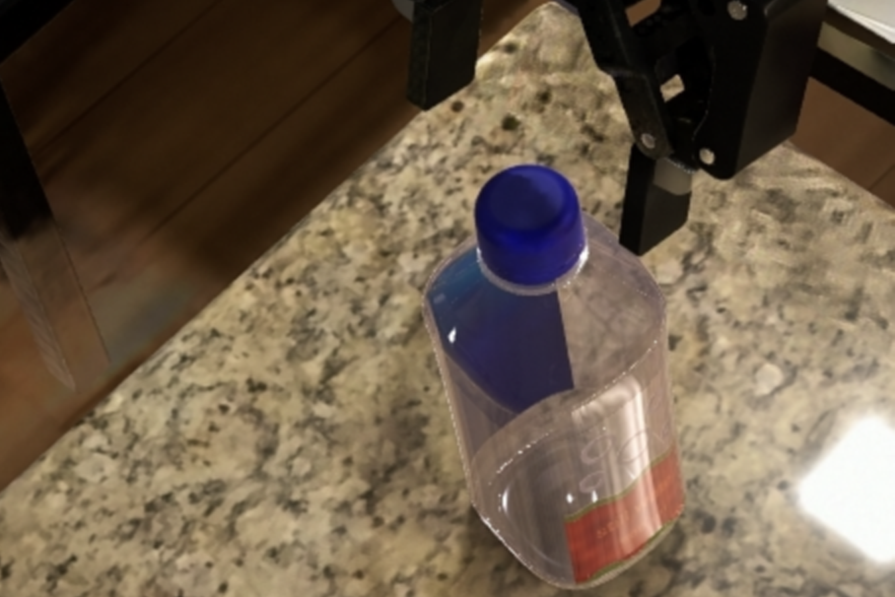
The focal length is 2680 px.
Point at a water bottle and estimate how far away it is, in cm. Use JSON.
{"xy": [602, 475], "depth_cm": 81.8}
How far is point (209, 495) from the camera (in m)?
0.93
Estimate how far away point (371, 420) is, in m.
0.93
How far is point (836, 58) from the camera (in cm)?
109.3
